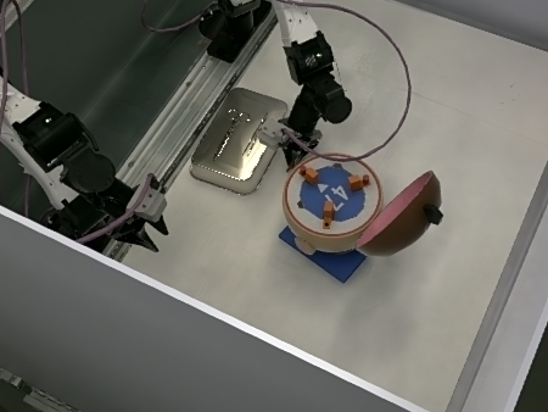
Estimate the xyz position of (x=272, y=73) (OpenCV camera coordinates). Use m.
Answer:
(-0.004, -0.304, 1.789)

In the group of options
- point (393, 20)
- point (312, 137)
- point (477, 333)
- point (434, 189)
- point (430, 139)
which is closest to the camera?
point (434, 189)

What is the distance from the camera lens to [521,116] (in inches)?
66.17

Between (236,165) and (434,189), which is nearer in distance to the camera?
(434,189)

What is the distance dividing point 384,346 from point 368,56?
70.7 cm

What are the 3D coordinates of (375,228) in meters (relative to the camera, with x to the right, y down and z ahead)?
(0.184, 0.041, 1.394)

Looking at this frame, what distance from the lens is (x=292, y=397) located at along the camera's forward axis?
57.5 cm

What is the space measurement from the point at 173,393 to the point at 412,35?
1.252 m

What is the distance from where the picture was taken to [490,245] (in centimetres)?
152.8

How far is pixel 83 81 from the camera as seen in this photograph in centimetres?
179.7

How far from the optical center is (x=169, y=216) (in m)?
1.615

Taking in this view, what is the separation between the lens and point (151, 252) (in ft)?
5.165

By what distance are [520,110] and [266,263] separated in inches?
26.17

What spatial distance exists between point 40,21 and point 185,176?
0.579 m

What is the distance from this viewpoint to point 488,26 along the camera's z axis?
1830mm

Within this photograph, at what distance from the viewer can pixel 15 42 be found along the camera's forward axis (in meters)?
1.867

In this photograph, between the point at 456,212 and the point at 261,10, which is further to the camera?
the point at 261,10
